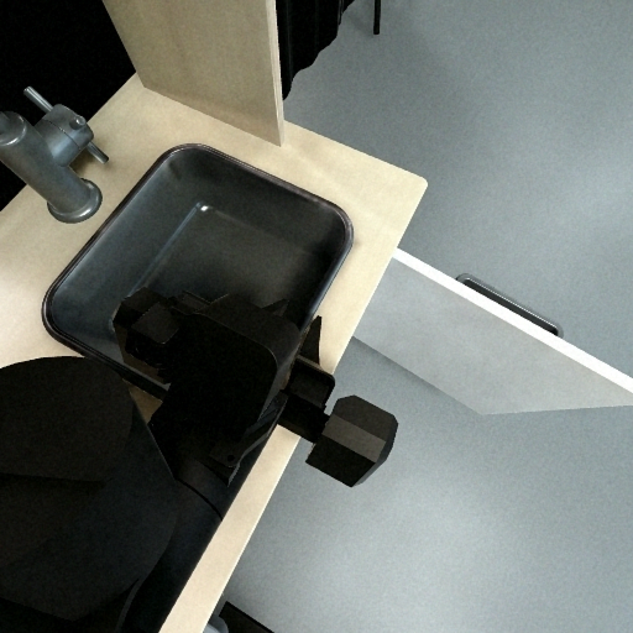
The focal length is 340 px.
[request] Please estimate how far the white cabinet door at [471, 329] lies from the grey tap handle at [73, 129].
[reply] About 451 millimeters
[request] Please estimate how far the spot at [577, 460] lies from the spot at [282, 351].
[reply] About 951 millimeters
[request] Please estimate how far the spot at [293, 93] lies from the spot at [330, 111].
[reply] About 144 millimeters
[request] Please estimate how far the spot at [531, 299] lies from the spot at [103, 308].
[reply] About 977 millimeters
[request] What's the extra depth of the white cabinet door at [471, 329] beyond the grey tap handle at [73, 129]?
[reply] About 147 millimeters
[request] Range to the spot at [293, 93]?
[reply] About 1122 millimeters
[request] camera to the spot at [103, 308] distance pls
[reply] About 347 millimeters
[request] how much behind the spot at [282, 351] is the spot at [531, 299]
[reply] About 765 millimeters
